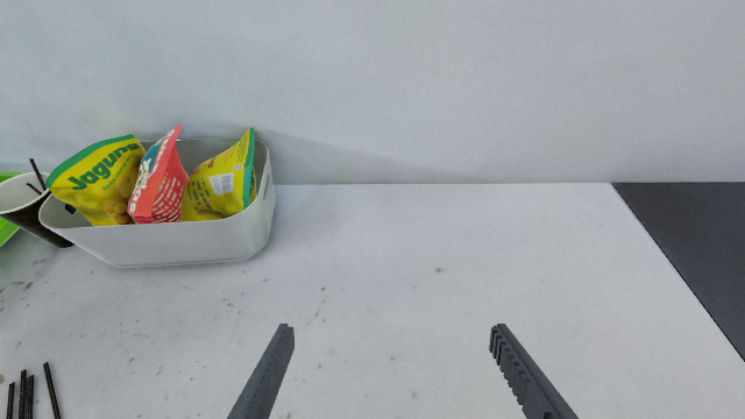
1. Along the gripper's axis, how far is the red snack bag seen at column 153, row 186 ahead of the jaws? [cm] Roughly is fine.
22 centimeters
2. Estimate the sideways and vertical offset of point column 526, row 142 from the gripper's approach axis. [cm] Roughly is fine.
right: 23 centimeters, then up: 8 centimeters
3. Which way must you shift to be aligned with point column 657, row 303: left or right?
right
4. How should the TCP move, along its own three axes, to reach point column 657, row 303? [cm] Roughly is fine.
right: 36 centimeters, then down: 12 centimeters, then forward: 23 centimeters
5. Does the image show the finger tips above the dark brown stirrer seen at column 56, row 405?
yes
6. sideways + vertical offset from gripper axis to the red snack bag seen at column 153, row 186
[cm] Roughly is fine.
left: 26 centimeters, then up: 4 centimeters
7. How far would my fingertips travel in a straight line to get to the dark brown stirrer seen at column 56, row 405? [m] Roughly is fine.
0.40 meters
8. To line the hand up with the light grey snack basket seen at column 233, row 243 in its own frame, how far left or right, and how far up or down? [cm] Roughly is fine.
left: 19 centimeters, then down: 4 centimeters
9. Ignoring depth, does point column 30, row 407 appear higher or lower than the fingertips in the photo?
lower
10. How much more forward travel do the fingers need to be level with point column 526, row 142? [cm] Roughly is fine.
35 centimeters
